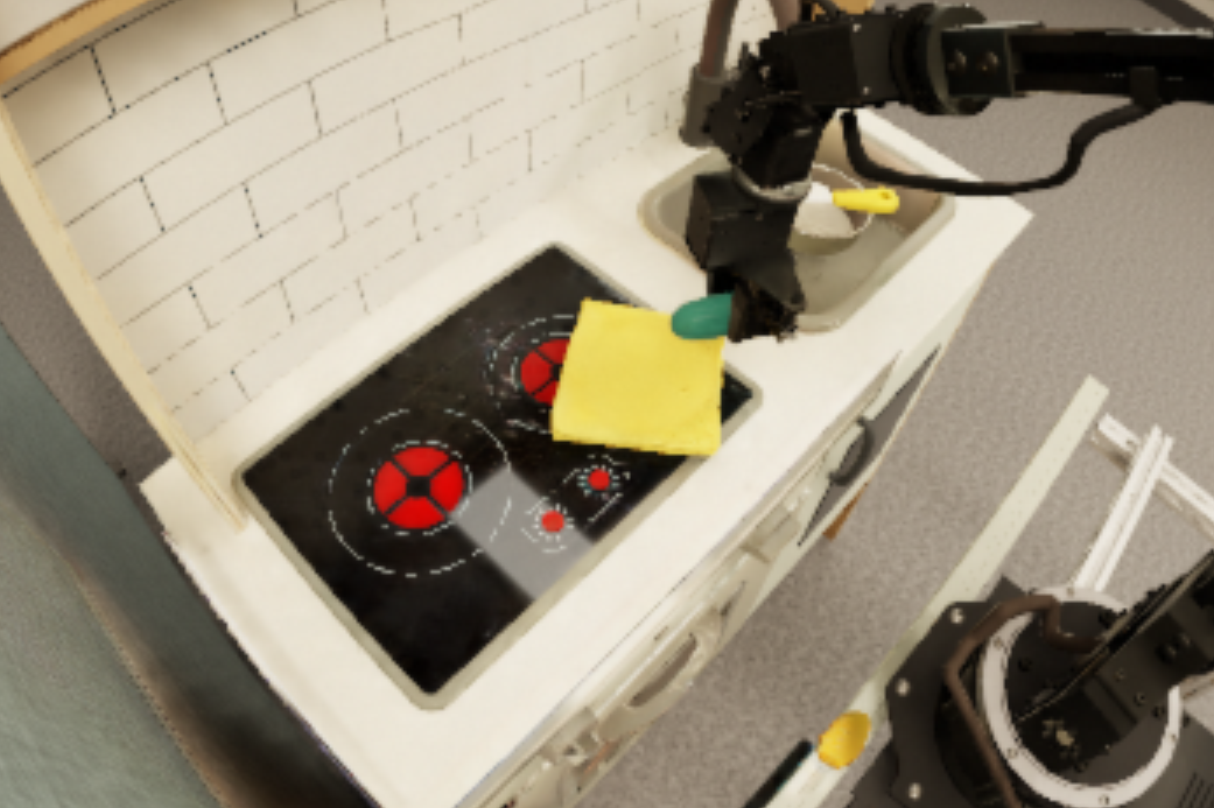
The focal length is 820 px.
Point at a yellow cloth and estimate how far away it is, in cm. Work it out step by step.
Pixel: (613, 372)
Opposite edges: (563, 369), (719, 388)
Span in pixels = √((719 − 563)² + (388 − 369)²) = 157 px
Actual span ≈ 9.5 cm
Depth = focal length × actual span / span in pixels = 820 × 9.5 / 157 = 49.6 cm
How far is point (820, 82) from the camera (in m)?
0.272
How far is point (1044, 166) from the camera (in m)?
1.831
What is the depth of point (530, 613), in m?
0.411
